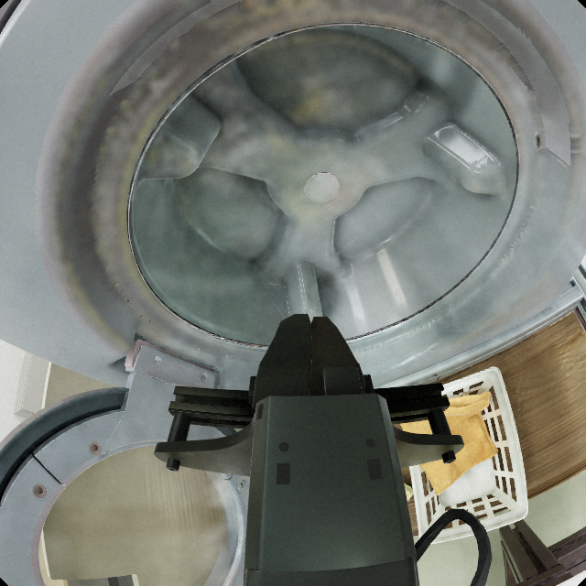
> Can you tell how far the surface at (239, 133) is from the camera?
About 15.2 centimetres from the camera.
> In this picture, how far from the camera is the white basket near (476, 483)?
Somewhere near 20.1 centimetres.
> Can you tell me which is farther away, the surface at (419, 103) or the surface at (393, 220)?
The surface at (393, 220) is further.
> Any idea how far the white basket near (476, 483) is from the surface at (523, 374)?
Best guess: 12.9 centimetres.
